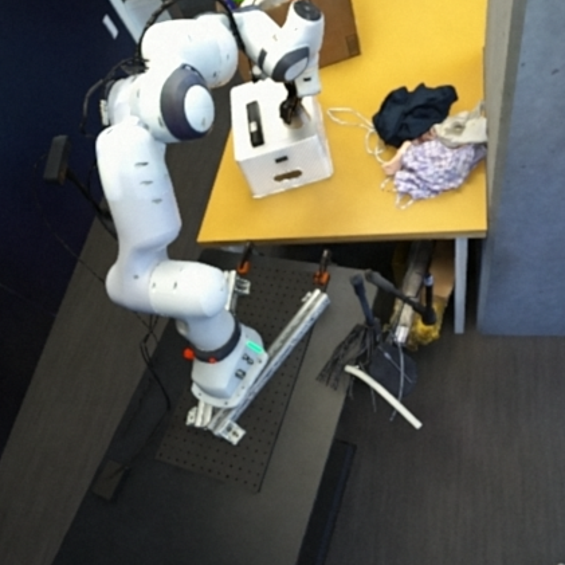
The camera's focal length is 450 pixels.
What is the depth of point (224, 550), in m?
1.037
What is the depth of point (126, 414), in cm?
126.2
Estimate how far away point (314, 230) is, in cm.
139.4
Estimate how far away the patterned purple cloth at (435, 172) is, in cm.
132.4
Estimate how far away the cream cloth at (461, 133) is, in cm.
135.0
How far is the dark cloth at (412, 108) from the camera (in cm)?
132.0
